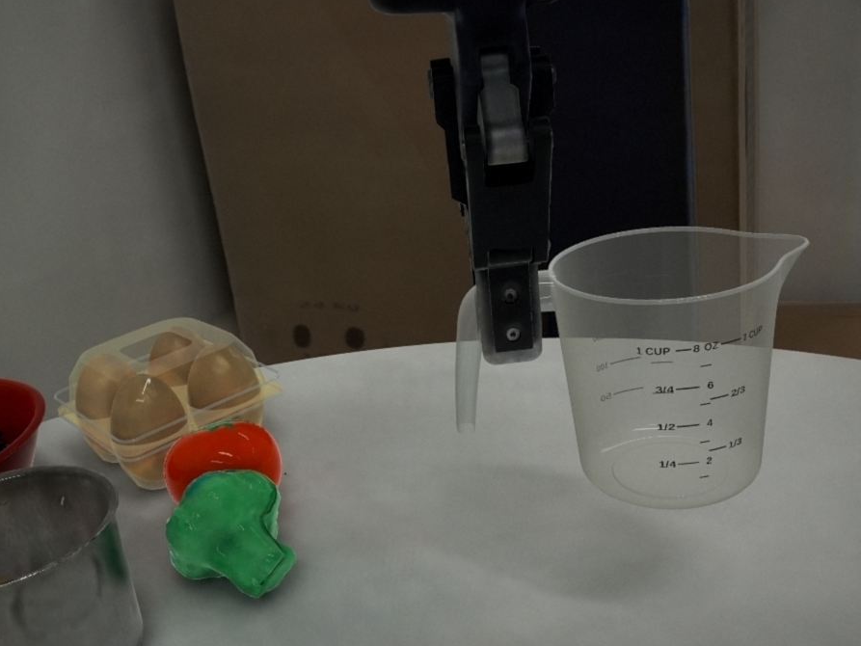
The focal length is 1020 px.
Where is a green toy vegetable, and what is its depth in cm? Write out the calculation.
Location: (227, 539)
Opposite edges: (210, 471), (242, 591)
Size in pixels = √((242 - 210)² + (591 - 471)²) = 124 px
Actual size ≈ 5.6 cm
Distance from the camera = focal length × actual size / size in pixels = 1020 × 5.6 / 124 = 46.1 cm
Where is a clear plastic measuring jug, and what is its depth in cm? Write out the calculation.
Location: (634, 298)
Opposite edges: (652, 508), (676, 226)
Size in pixels = √((676 - 652)² + (508 - 226)²) = 283 px
Actual size ≈ 11.3 cm
Distance from the camera = focal length × actual size / size in pixels = 1020 × 11.3 / 283 = 40.7 cm
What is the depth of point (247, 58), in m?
1.028
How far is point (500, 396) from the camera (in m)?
0.616
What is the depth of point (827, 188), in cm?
119.1
